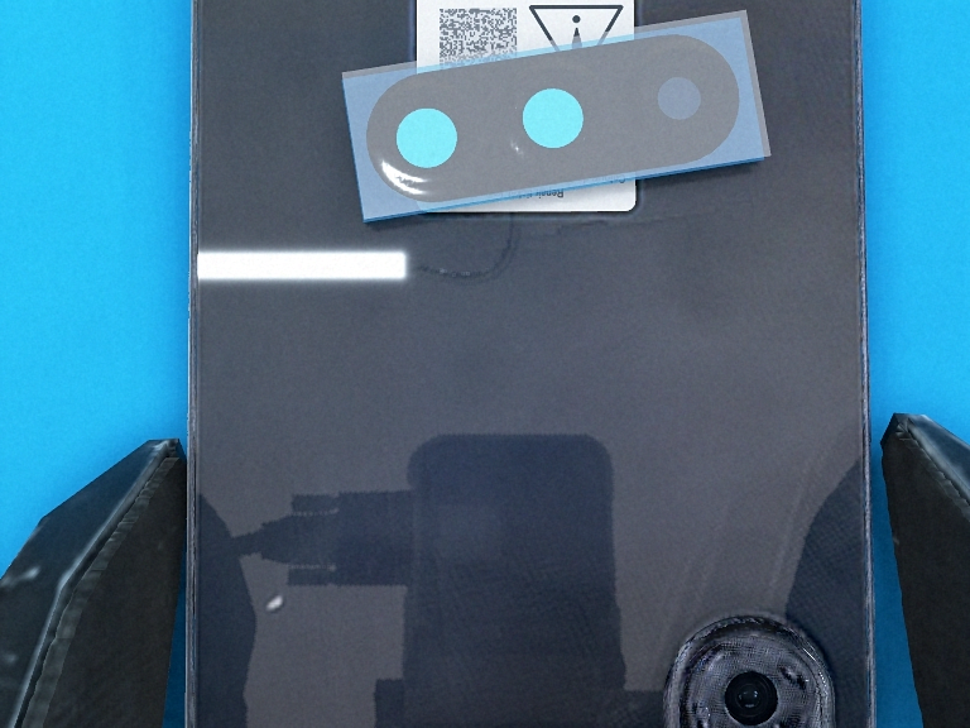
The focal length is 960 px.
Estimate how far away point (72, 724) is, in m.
0.080
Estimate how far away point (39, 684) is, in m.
0.077
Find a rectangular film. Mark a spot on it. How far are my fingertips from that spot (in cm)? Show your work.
Where the fingertips would meet: pixel (528, 441), depth ≈ 11.2 cm
Rectangular film: pixel (587, 113), depth ≈ 10.4 cm
Ahead = object depth - fingertip depth = 10.4 - 11.2 = -0.8 cm
Right of the fingertips ≈ 0.6 cm
Down from the fingertips ≈ -3.6 cm
Distance = √(ahead² + right² + down²) = √((-0.8)² + 0.6² + (-3.6)²) = 3.7 cm
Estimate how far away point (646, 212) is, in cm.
10.8
